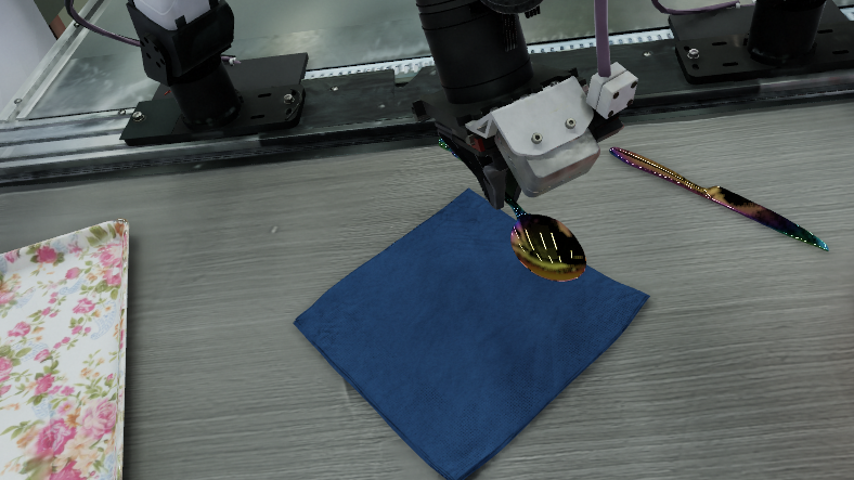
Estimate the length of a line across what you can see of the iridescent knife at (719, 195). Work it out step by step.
True size ≈ 19.7 cm
Opposite edges: (611, 147), (824, 243)
Apparent size = √((824 − 611)² + (243 − 147)²) = 234 px
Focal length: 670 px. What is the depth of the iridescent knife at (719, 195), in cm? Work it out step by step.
Depth = focal length × true size ÷ apparent size = 670 × 19.7 ÷ 234 = 56.4 cm
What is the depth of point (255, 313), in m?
0.553
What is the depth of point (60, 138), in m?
0.779
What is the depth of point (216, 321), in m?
0.553
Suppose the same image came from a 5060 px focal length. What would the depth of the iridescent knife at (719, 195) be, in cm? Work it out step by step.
Depth = focal length × true size ÷ apparent size = 5060 × 19.7 ÷ 234 = 426.0 cm
